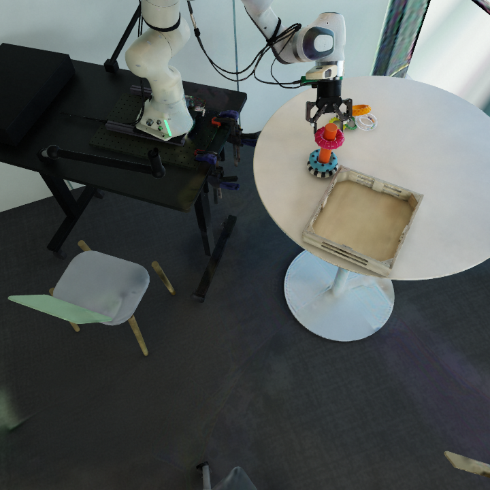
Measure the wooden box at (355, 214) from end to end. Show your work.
True span ≈ 27.9 cm
Edge pixels: (321, 199), (406, 236)
Apparent span = sqrt((406 - 321)^2 + (236 - 199)^2) = 93 px
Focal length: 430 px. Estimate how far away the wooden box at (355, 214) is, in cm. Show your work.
Depth = focal length * true span / apparent span = 430 * 27.9 / 93 = 129.0 cm
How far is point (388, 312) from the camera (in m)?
2.325
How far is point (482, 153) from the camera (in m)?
1.511
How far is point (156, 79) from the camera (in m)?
1.422
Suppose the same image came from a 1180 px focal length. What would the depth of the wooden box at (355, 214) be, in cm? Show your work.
Depth = focal length * true span / apparent span = 1180 * 27.9 / 93 = 354.0 cm
